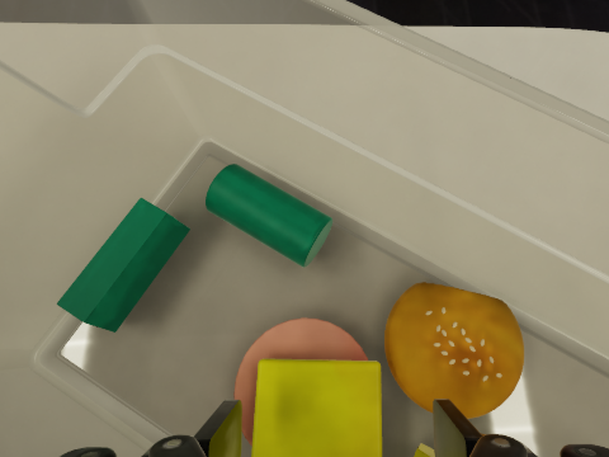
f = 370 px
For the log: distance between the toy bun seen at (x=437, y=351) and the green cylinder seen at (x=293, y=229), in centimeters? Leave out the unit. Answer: 8.7
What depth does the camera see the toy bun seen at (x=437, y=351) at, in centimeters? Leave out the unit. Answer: 16.4
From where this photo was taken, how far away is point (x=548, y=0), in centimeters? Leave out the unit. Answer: 117.2
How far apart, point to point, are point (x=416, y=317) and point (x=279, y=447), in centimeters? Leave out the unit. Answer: 8.3
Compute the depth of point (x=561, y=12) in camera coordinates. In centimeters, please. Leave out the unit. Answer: 115.5
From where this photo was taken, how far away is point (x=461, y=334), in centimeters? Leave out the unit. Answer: 16.5
